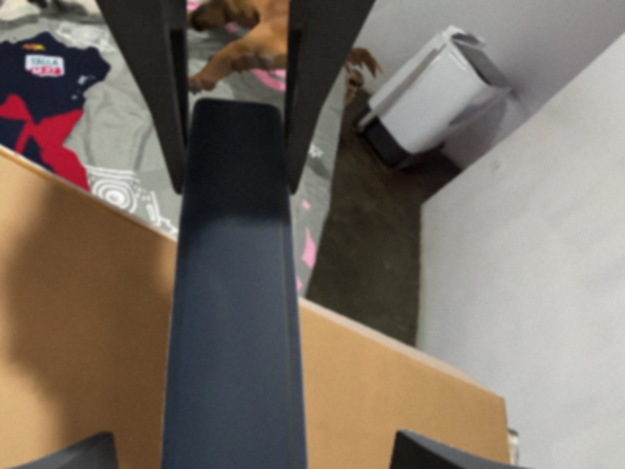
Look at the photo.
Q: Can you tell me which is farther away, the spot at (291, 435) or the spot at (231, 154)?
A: spot at (231, 154)
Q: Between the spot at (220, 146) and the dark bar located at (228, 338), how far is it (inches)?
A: 3
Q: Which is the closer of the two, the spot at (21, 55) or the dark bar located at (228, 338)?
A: dark bar located at (228, 338)
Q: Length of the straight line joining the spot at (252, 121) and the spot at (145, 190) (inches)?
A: 25
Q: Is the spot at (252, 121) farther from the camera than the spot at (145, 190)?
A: No
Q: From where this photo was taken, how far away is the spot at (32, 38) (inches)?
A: 29
